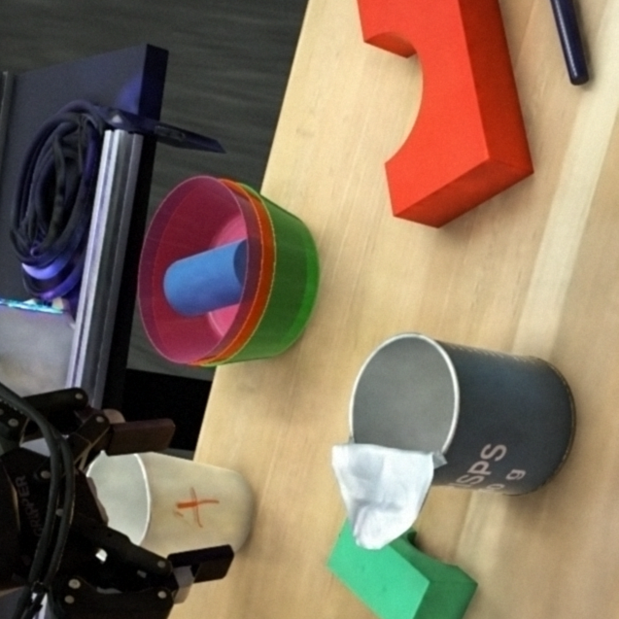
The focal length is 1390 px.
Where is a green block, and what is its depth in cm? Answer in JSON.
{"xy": [402, 591], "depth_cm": 73.6}
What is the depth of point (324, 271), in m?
0.882
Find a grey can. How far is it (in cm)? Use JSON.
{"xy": [514, 450], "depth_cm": 68.3}
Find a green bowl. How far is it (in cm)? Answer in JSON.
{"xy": [283, 313], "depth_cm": 85.9}
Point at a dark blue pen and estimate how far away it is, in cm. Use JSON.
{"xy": [565, 18], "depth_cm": 73.3}
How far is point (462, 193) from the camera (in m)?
0.764
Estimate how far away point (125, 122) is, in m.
1.228
